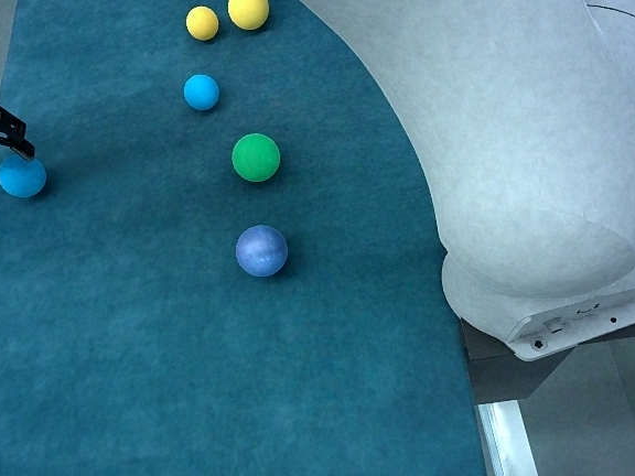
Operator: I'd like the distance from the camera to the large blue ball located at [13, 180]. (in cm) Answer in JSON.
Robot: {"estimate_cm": 76.2}
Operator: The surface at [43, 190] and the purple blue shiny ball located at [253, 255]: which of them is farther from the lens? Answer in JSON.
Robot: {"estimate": "surface at [43, 190]"}
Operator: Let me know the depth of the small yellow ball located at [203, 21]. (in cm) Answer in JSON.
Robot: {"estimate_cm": 82.5}
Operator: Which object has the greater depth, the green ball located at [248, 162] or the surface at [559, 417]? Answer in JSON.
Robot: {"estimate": "surface at [559, 417]"}
